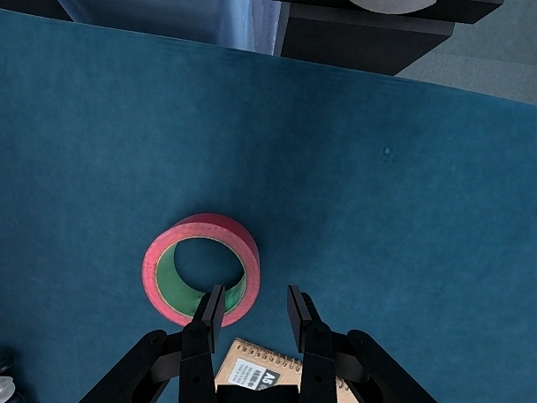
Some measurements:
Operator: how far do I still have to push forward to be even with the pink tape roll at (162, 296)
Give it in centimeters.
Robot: Roughly 2.8 cm.
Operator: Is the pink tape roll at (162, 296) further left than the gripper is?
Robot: Yes.
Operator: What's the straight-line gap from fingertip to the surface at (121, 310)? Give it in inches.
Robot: Roughly 6.9 in.
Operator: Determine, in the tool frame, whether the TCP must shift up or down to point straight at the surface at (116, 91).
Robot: Up.
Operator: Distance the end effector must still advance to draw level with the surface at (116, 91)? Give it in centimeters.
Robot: Roughly 6.3 cm.
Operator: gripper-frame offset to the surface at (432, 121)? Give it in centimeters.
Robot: Right: 16.1 cm, up: 13.7 cm and forward: 6.3 cm.
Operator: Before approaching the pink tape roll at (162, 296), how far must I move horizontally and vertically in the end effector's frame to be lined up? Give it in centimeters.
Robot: Left: 8.3 cm and down: 1.7 cm.
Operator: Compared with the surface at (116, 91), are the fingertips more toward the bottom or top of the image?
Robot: Bottom.
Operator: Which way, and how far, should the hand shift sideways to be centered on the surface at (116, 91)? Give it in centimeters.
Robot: Left: 12.4 cm.
